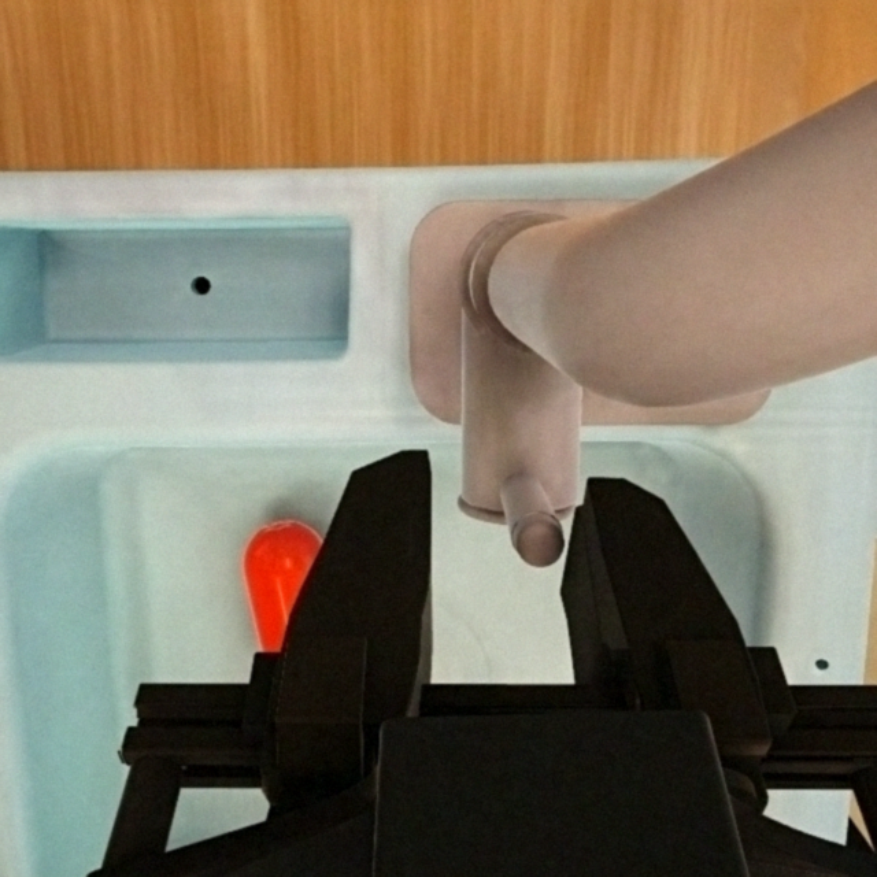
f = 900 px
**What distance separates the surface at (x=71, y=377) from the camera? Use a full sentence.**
In camera coordinates, the surface at (x=71, y=377) has a depth of 22.6 cm.

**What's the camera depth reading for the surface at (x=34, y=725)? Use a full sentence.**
Looking through the camera, the surface at (x=34, y=725) is about 25.7 cm away.

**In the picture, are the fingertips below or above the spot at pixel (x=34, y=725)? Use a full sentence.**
In the picture, the fingertips are above the spot at pixel (x=34, y=725).

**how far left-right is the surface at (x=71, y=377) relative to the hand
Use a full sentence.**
In the left-right direction, the surface at (x=71, y=377) is displaced from the claw by 10.3 cm left.

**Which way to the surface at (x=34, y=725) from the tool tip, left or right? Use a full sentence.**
To bring the tool in line with the surface at (x=34, y=725), nudge it left.

